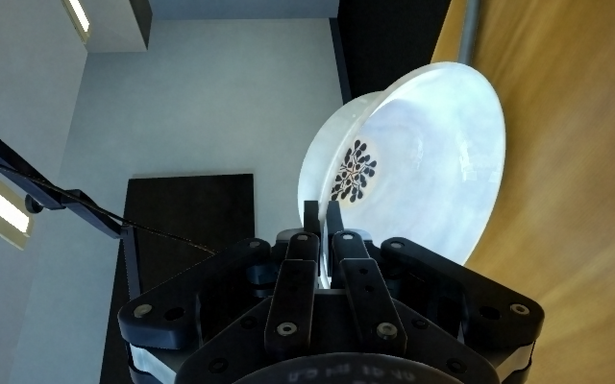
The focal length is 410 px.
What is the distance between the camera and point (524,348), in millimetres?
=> 120 mm
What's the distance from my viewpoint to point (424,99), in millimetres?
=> 231 mm
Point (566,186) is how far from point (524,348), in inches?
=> 5.2 in
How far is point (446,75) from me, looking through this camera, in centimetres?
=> 20.6 cm
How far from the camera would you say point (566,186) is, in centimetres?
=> 21.8 cm
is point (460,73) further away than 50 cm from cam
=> nope
